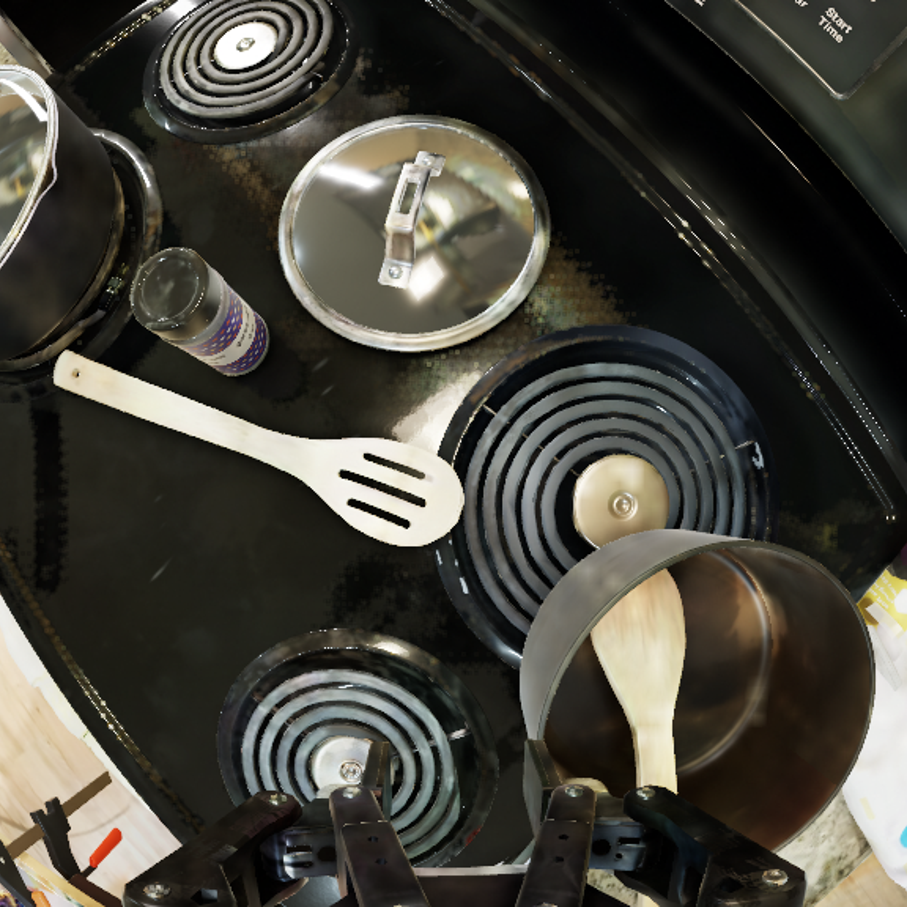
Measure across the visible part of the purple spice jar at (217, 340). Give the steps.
Physical size ≈ 4.2 cm
Edges: (201, 360), (247, 304)
Apparent size = sqrt((247 - 201)^2 + (360 - 304)^2) = 72 px
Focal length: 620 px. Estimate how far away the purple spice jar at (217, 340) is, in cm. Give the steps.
Depth = focal length * physical size / apparent size = 620 * 4.2 / 72 = 36.2 cm
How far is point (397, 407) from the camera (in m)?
0.381
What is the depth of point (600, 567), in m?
0.300
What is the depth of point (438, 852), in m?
0.350
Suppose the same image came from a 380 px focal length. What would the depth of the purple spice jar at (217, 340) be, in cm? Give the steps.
Depth = focal length * physical size / apparent size = 380 * 4.2 / 72 = 22.2 cm
